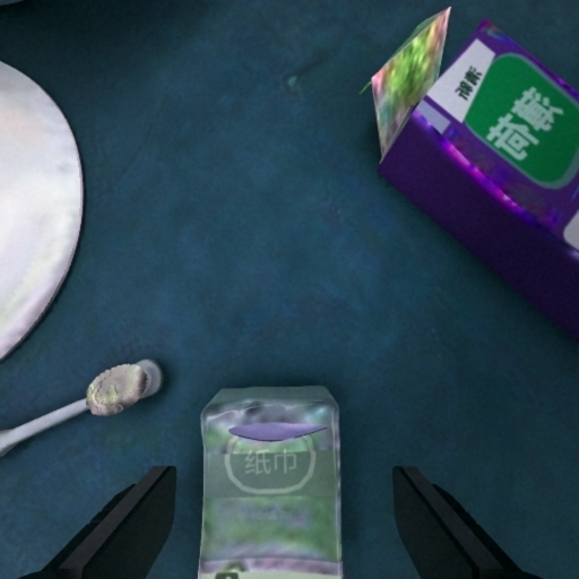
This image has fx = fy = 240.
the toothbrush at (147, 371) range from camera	4.3 inches
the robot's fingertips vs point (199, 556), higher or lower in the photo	Higher
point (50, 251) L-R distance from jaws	4.7 inches to the left
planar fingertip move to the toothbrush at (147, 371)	2.5 inches to the left; 1.5 inches up
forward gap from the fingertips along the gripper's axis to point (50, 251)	0.8 inches
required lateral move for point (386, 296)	Right
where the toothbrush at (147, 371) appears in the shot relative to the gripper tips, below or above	Above
